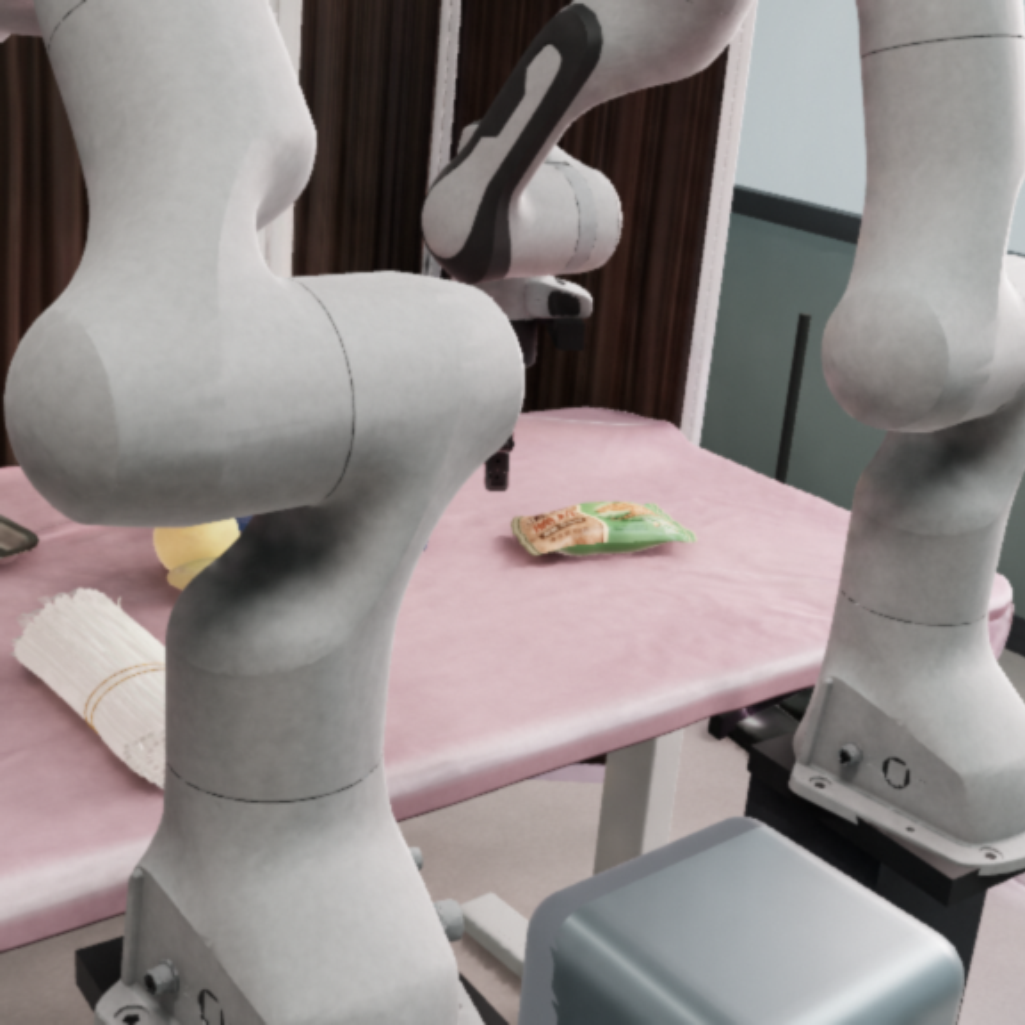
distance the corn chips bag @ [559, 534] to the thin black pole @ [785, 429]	150 centimetres
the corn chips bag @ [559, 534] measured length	19 centimetres
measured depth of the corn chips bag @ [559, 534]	147 centimetres
